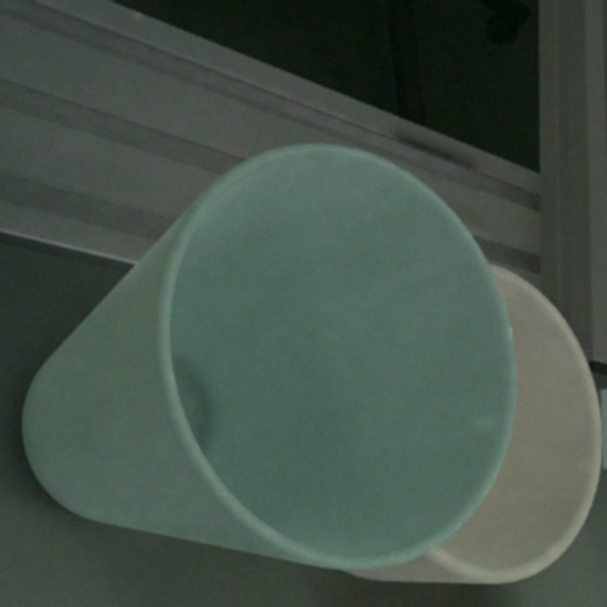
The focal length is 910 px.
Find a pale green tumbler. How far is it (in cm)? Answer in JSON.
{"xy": [323, 310], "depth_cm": 23.8}
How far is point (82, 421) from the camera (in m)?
0.20
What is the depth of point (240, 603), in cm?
29.0
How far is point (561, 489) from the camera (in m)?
0.31
